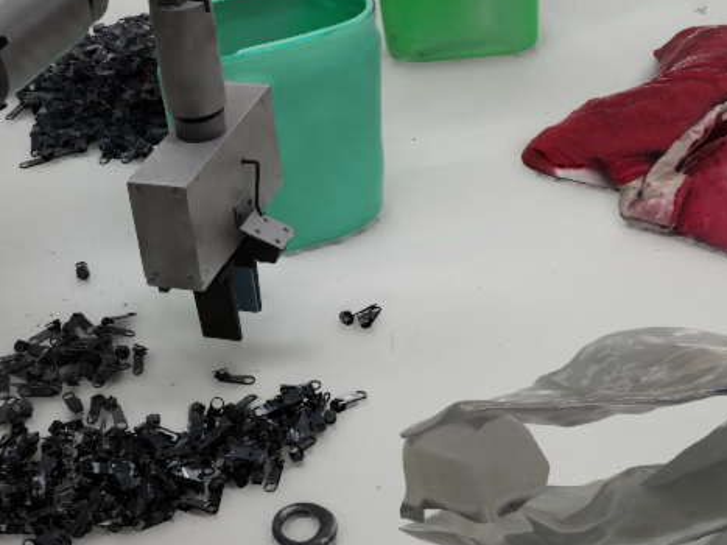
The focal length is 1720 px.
### What's the distance to the spot at pixel <164, 59> from the camera position? Use m. Reply in plain English.
Seen from the camera, the spot at pixel <164, 59> lies at a depth of 1.15 m.

### depth check: the spot at pixel <237, 441> beyond the spot at pixel <607, 355>? Answer yes or no.
Yes.

### Let me know the depth of the spot at pixel <646, 136>. Use m. Reply in plain English.
By my estimate, the spot at pixel <646, 136> is 1.47 m from the camera.

### Please determine whether the spot at pixel <112, 87> is closer to the camera than the spot at pixel <318, 396>. Answer yes or no.
No.

### From where this photo was taken, how far away is the spot at pixel <101, 42>? Use m. Reply in plain English.
The distance between the lens and the spot at pixel <101, 42> is 1.80 m.

